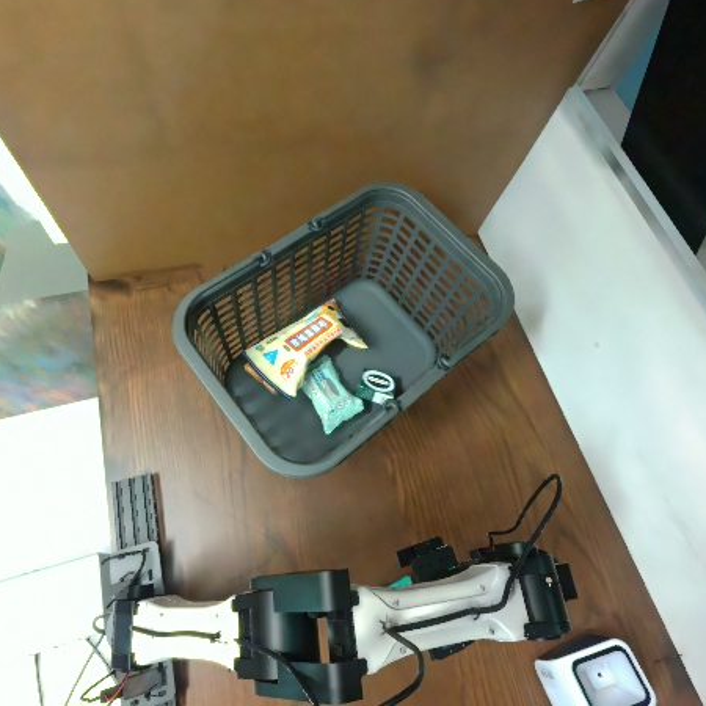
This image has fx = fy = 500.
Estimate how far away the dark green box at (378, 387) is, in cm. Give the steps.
Real span ≈ 6.4 cm
Opposite edges: (359, 381), (395, 393)
Apparent span = √((395 − 359)² + (393 − 381)²) = 38 px
Distance = focal length × real span / apparent span = 500 × 6.4 / 38 = 84.2 cm
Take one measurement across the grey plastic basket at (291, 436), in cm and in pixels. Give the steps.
Real span ≈ 29.9 cm
Opposite edges: (284, 236), (411, 405)
Apparent span = √((411 − 284)² + (405 − 236)²) = 211 px
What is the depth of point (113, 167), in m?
0.734
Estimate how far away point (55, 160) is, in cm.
70.2
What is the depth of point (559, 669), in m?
0.707
